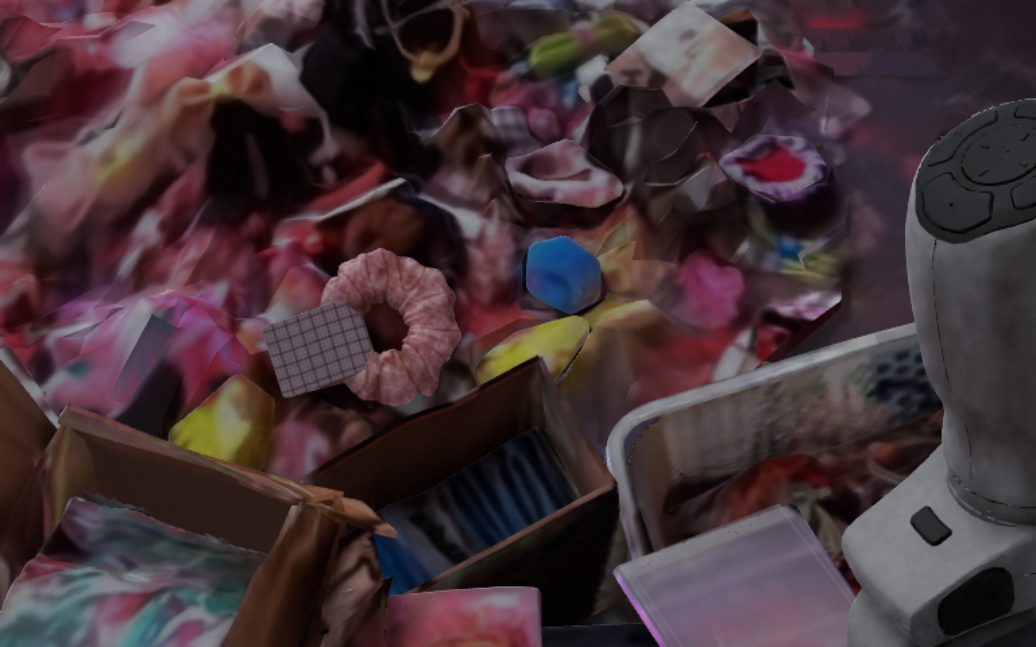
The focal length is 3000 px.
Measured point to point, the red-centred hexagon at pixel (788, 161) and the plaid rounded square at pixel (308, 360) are 1 foot apart.
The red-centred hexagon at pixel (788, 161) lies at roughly 6 feet from the camera.
